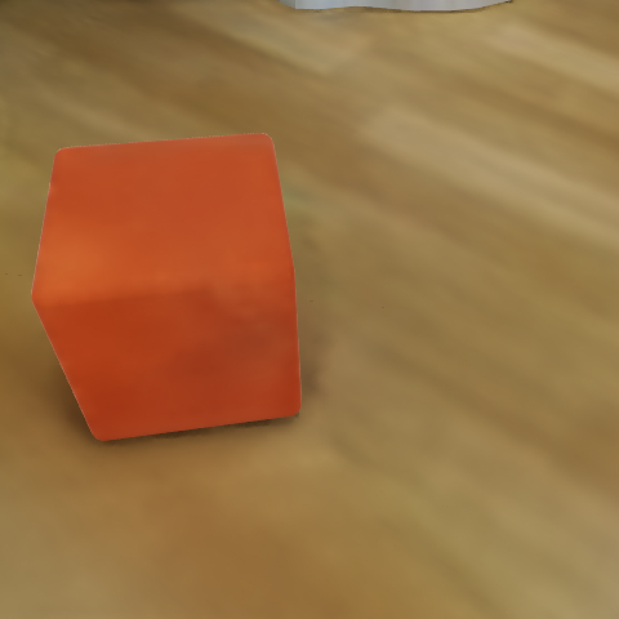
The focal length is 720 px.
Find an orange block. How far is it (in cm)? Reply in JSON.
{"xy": [127, 298], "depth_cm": 13.9}
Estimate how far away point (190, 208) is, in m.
0.153
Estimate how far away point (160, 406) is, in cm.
16.7
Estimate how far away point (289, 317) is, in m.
0.152
